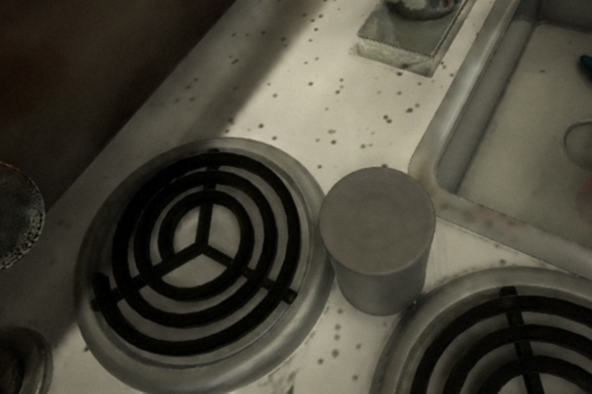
[request] Let me check the distance from the dark grey disc at pixel (5, 223) to the grey cylinder at pixel (365, 254).
[reply] 13.9 cm.
[request] How far is the grey cylinder from me, looking through this camera?
[reply] 15.1 cm.
[request] The grey cylinder — how wide is it in reality?
[reply] 3.9 cm.
